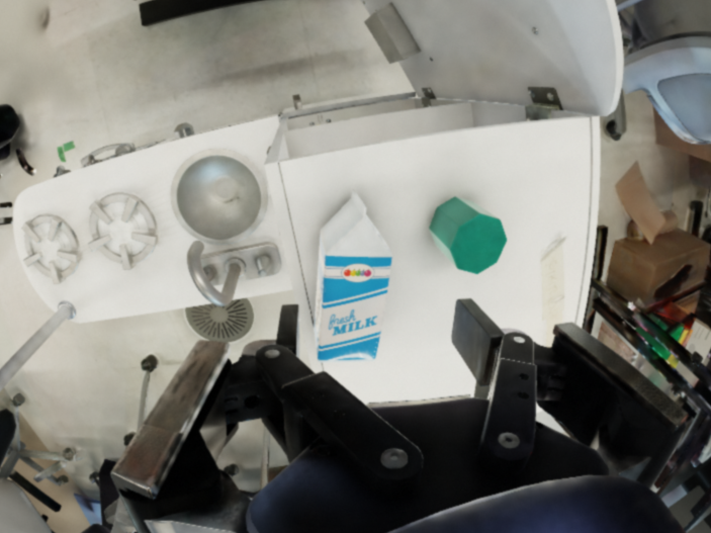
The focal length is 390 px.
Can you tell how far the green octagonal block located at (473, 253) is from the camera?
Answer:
23.2 centimetres from the camera.
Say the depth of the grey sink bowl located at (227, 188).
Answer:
66.0 centimetres.
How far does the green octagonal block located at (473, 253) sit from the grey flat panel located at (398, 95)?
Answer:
Straight line: 52.2 centimetres.
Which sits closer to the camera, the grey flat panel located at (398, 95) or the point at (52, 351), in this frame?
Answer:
It looks like the grey flat panel located at (398, 95) is nearer.
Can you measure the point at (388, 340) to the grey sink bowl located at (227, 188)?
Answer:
Around 48.4 centimetres, point to point.
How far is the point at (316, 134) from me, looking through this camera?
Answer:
Somewhere near 43.5 centimetres.
